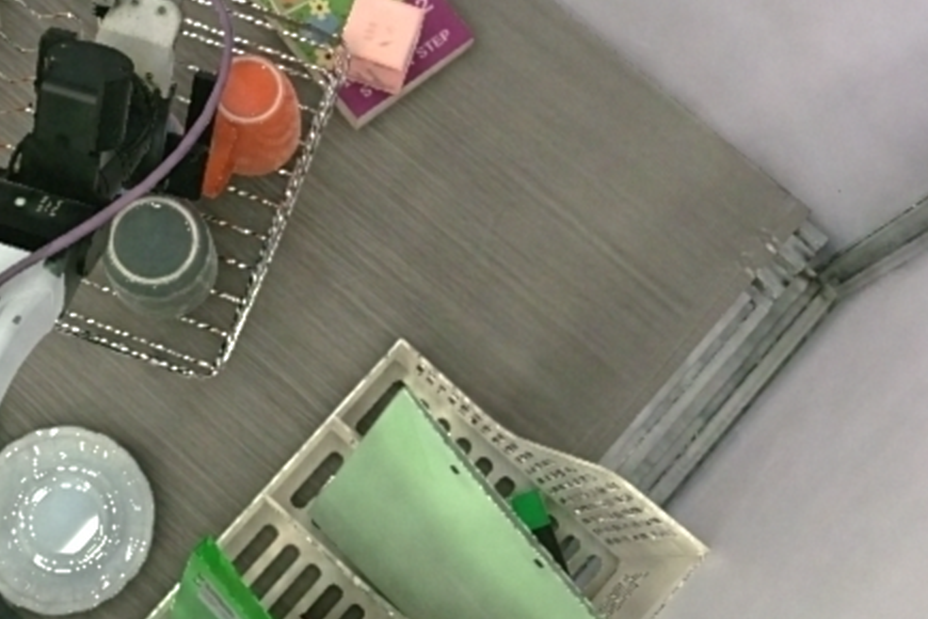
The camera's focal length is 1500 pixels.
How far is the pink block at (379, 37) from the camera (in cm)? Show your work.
Real size ≈ 7.5 cm
Edge pixels: (364, 82), (392, 0)
Apparent size = √((392 − 364)² + (82 − 0)²) = 87 px
Depth = focal length × real size / apparent size = 1500 × 7.5 / 87 = 129.3 cm
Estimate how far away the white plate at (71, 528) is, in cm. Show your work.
Real size ≈ 14.9 cm
Edge pixels: (20, 437), (102, 601)
Apparent size = √((102 − 20)² + (601 − 437)²) = 183 px
Depth = focal length × real size / apparent size = 1500 × 14.9 / 183 = 122.1 cm
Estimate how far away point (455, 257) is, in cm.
129.6
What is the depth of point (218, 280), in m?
1.286
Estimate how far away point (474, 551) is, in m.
1.023
